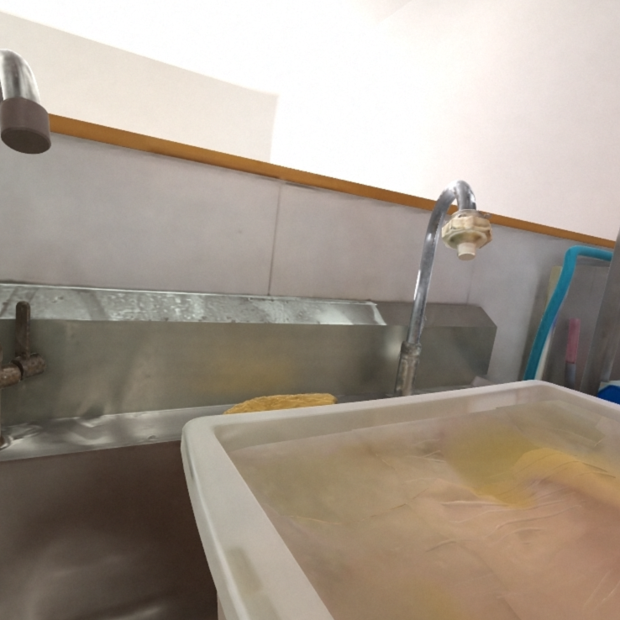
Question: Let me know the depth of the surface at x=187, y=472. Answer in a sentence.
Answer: That's 10.0 inches.

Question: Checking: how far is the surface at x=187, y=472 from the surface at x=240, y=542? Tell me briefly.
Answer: Somewhere around 3.1 inches.

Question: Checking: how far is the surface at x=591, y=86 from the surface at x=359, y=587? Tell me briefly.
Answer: About 83.1 inches, straight-line.

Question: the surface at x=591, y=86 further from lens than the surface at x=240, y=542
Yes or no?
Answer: yes

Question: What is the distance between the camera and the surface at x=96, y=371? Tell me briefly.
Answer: Roughly 16.7 inches from the viewpoint.

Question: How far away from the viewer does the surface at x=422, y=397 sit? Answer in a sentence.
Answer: The depth is 17.1 inches.

